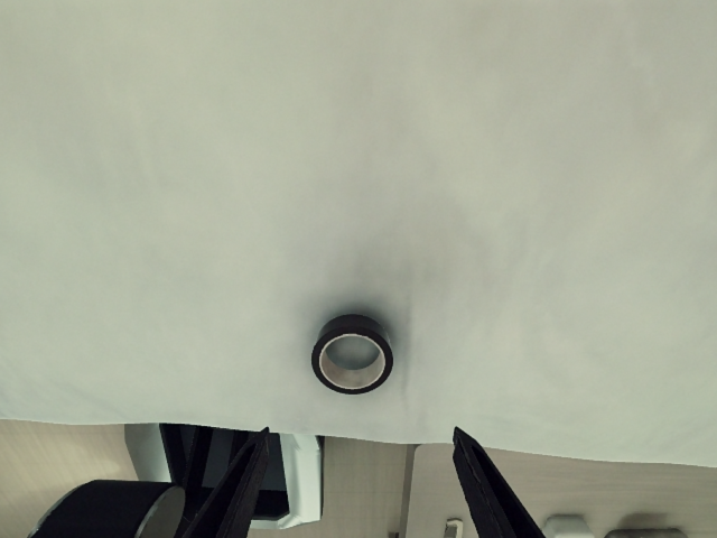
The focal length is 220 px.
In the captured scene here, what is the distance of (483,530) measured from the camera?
7.2 cm

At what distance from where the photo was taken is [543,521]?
0.32m

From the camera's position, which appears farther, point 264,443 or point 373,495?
point 373,495

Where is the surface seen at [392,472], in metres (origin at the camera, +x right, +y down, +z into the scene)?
(0.155, 0.920, 1.007)

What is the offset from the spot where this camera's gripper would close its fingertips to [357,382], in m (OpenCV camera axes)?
(-0.002, 0.005, 0.053)

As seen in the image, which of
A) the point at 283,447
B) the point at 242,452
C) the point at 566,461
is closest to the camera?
the point at 242,452

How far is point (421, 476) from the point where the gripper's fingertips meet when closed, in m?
0.29

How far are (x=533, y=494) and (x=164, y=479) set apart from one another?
0.91 metres

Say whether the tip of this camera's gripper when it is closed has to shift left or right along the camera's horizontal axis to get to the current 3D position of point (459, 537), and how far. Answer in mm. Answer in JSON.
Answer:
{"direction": "right", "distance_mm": 145}

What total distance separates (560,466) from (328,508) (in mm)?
1280

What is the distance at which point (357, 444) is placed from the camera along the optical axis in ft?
3.14

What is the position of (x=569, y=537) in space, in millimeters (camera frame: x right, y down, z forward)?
(280, 356, 295)

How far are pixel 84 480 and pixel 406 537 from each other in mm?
1622

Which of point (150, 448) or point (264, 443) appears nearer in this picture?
point (264, 443)

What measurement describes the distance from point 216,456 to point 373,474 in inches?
27.49

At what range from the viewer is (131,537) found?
0.29m

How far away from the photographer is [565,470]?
0.935ft

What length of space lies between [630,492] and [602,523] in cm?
7.0

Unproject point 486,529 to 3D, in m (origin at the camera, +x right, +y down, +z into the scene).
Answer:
(0.040, 0.082, 0.070)

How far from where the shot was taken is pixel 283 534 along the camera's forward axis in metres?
1.15

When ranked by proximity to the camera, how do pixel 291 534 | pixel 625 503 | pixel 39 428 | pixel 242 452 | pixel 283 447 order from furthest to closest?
pixel 291 534 > pixel 39 428 > pixel 283 447 > pixel 625 503 > pixel 242 452

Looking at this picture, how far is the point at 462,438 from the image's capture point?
9.2 centimetres

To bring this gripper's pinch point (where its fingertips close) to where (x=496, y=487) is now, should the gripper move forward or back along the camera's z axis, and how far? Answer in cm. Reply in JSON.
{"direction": "back", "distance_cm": 2.1}

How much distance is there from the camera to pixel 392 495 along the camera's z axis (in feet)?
3.46

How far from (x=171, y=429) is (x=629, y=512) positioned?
957 millimetres

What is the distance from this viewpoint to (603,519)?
1.032 feet

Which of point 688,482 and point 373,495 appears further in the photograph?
point 373,495
